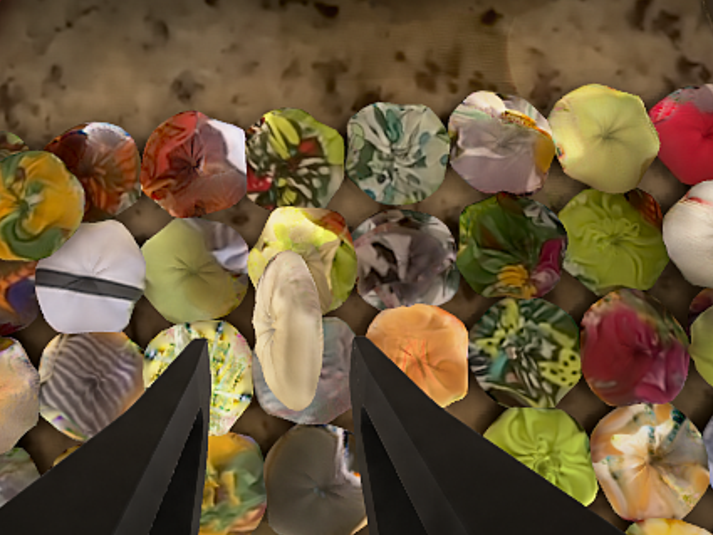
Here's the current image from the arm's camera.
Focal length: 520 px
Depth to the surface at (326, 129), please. 176mm
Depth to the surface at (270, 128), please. 172mm
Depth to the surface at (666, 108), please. 196mm
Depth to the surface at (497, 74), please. 194mm
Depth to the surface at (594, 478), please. 180mm
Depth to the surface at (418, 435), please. 74mm
